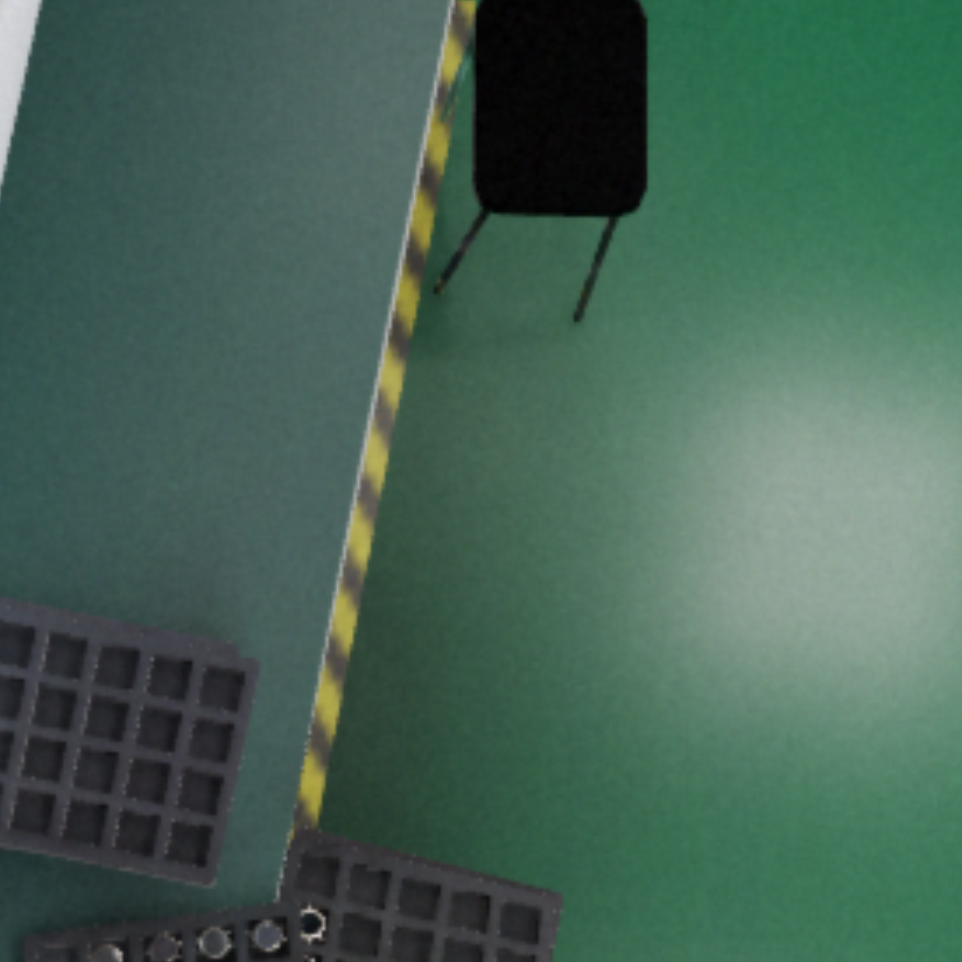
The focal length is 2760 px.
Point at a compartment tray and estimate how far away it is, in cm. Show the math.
Pixel: (145, 774)
Edges: (76, 859), (124, 630)
Size in pixels = sqrt((124 - 76)^2 + (859 - 630)^2) = 234 px
Real size: about 31.0 cm
Distance from the camera = focal length * real size / size in pixels = 2760 * 31.0 / 234 = 365.6 cm
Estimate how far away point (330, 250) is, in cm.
385.1
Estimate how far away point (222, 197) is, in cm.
386.1
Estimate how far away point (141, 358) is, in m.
3.828
